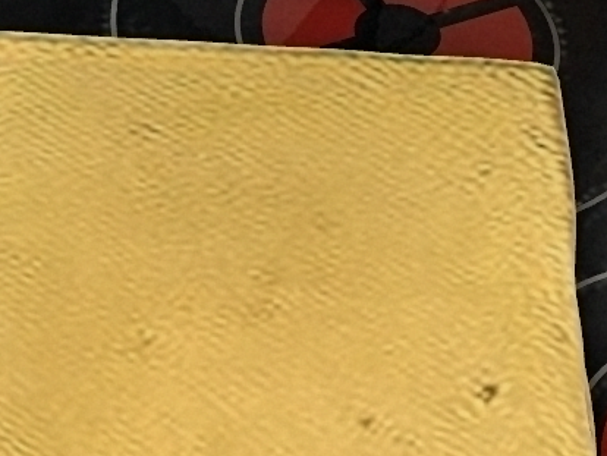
Next, the distance between the surface at column 203, row 97 and the yellow cloth at pixel column 213, row 286.
approximately 0.042 m
How far from the camera would you say the surface at column 247, row 361 is?
approximately 0.329 m
What's the spatial distance between the surface at column 515, row 352 and the surface at column 247, row 361?
approximately 0.042 m
How far is the yellow cloth at pixel column 213, row 286 from me, looking through this camera?
approximately 0.339 m
From the camera's point of view, which is nearer: the surface at column 376, row 27 or the surface at column 69, row 326?
the surface at column 69, row 326
So how far away from us is the surface at column 54, row 406 in this picture?
approximately 0.317 m
The surface at column 69, row 326 from the surface at column 295, row 370, distance?
approximately 0.035 m
Estimate how far from the lens the surface at column 295, row 370 is.
approximately 0.329 m
